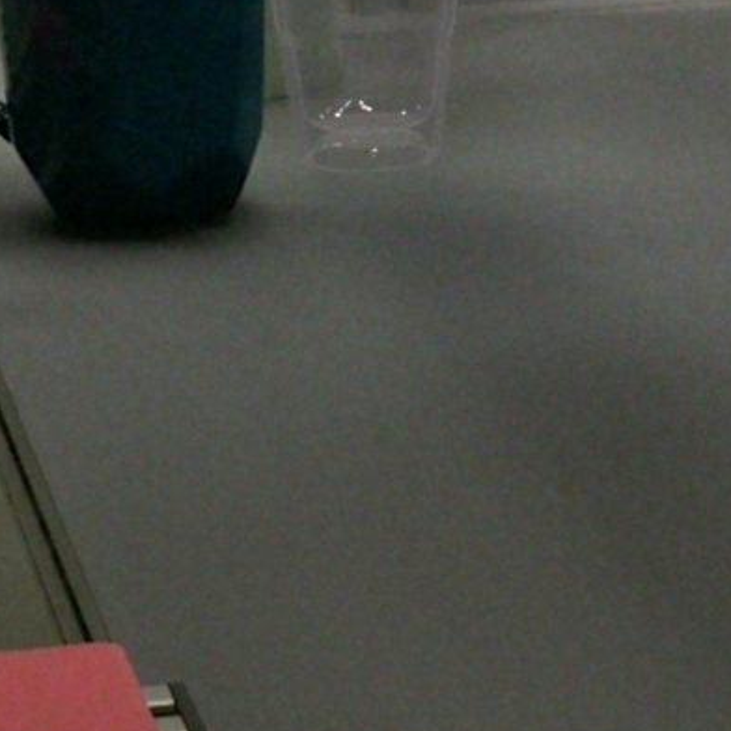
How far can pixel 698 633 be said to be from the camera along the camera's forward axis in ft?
3.152

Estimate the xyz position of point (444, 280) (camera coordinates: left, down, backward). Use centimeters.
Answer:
(-2.3, -2.5, -126.4)

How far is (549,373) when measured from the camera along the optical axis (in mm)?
1165

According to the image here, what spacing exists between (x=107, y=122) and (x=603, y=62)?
0.294 metres

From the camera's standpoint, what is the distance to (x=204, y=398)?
3.791ft

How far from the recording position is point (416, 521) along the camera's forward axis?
104.6 centimetres

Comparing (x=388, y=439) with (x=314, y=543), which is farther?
(x=388, y=439)

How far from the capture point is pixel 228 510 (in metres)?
1.060

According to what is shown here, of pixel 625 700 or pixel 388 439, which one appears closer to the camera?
pixel 625 700

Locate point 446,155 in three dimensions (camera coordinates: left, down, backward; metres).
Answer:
(-0.026, -0.069, -1.419)

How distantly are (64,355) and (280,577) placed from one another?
8.27 inches

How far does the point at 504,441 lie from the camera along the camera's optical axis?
1.107 m

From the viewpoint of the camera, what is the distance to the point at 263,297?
1.254m

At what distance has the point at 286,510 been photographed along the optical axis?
105.8 cm

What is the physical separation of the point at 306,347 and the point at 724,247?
6.10 inches

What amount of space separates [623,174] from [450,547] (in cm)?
37.8

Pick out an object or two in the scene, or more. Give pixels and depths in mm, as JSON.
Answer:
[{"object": "tumbler", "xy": [388, 19], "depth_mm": 1378}, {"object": "blue mug", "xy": [137, 79], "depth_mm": 1303}]
